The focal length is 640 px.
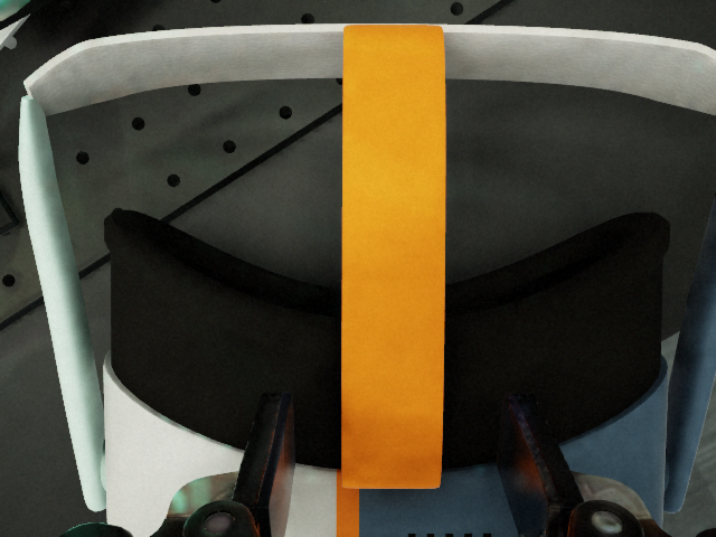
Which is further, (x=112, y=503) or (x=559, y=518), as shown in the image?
(x=112, y=503)

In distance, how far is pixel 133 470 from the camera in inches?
7.01

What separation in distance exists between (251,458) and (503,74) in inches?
5.17

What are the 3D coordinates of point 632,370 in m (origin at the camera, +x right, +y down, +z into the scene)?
(0.076, 0.028, 0.178)

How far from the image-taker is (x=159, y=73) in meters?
0.182

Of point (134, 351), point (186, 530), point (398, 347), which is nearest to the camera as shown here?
point (186, 530)

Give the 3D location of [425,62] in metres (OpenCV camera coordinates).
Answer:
(0.016, -0.050, 0.156)

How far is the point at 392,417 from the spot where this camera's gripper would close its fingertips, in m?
0.002

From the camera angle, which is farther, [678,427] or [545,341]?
[678,427]

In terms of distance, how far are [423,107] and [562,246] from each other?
100 mm

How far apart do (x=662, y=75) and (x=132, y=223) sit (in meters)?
0.157

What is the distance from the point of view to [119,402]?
0.180 metres

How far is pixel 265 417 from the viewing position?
13.8 cm

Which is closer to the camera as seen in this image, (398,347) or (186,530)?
(186,530)

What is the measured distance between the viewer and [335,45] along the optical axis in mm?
170

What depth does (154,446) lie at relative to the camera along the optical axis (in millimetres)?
174

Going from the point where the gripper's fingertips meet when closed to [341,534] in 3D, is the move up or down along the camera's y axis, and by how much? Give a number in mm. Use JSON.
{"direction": "down", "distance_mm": 34}

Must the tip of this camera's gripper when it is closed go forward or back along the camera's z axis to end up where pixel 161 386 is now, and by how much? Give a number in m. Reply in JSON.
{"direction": "forward", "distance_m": 0.020}

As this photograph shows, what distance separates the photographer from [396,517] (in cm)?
17.0

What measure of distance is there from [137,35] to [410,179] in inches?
3.06

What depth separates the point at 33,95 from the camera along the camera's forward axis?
16.6 centimetres

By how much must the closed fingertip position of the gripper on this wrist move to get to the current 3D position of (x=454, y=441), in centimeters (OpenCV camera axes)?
(1.7, 0.9, 1.5)

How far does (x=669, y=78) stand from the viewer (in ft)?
0.579

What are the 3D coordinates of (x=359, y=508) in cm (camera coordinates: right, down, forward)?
(0.0, 6.3, 16.9)

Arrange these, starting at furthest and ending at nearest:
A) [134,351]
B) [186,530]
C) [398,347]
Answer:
[134,351]
[398,347]
[186,530]

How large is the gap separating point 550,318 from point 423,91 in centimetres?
6.7

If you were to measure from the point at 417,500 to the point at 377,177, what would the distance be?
0.085 meters
